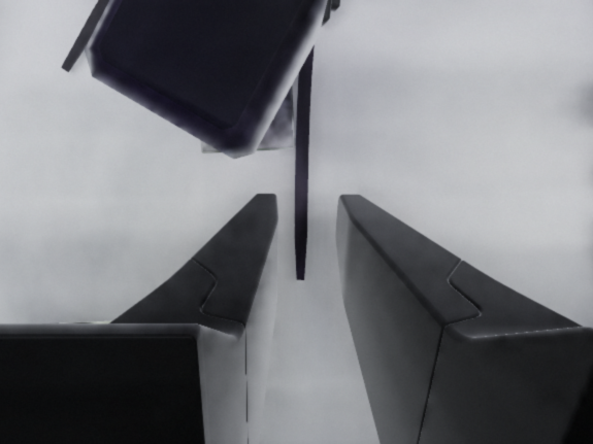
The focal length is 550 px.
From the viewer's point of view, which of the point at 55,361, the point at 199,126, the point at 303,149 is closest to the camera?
the point at 55,361

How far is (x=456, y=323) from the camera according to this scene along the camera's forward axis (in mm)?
62

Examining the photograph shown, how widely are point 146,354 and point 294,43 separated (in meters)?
0.04

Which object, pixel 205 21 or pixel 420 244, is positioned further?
pixel 420 244

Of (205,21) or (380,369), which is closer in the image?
(205,21)

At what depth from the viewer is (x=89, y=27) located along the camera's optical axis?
0.374 ft

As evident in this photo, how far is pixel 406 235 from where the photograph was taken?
0.09 metres

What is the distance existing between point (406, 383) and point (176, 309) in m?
0.03

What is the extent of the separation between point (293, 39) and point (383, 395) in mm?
55

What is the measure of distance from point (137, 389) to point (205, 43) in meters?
0.04

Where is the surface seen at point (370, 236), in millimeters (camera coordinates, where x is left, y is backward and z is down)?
(-12, -86, 2)

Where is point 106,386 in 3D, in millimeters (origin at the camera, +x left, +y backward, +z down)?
(13, -38, 12)

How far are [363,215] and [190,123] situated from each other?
0.05 meters

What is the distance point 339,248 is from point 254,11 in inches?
2.36

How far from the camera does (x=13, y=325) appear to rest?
0.04 metres

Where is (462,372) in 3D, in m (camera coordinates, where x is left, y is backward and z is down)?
(-0.017, -0.058, 0.016)

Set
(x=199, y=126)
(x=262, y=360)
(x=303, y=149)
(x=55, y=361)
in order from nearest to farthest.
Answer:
(x=55, y=361) → (x=199, y=126) → (x=262, y=360) → (x=303, y=149)

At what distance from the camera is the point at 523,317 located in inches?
2.50

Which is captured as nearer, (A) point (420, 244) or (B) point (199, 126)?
(B) point (199, 126)

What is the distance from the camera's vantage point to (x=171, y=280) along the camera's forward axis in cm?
7.0

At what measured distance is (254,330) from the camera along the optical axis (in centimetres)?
6.9

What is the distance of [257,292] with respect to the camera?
0.07 meters

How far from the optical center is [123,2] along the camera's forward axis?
5.4cm
